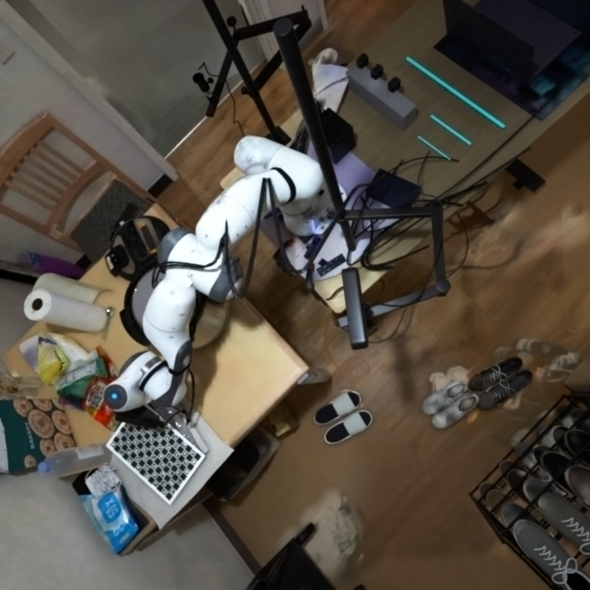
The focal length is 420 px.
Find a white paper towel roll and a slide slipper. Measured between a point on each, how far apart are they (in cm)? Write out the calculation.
White paper towel roll: at (75, 311), depth: about 144.5 cm
Slide slipper: at (347, 426), depth: about 199.1 cm
Difference across the image: about 114.8 cm
Depth difference = 199.1 - 144.5 = 54.6 cm
Straight-line distance = sqrt(difference across the image^2 + depth difference^2) = sqrt(114.8^2 + 54.6^2) = 127.1 cm
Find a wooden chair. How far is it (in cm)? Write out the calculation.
Location: (95, 245)
Edge pixels: (61, 241), (117, 168)
Size in the image = sqrt((117 - 61)^2 + (241 - 168)^2) = 92 px
Actual size: about 46.6 cm
Depth = focal length * actual size / size in the image = 420 * 46.6 / 92 = 212.7 cm
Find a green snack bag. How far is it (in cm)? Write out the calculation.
Location: (78, 382)
Edge pixels: (57, 392), (106, 370)
Size in the image = sqrt((106 - 57)^2 + (392 - 370)^2) = 54 px
Actual size: about 18.7 cm
Depth = focal length * actual size / size in the image = 420 * 18.7 / 54 = 145.4 cm
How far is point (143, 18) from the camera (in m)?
2.163
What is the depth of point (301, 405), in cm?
213.4
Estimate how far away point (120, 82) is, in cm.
248.4
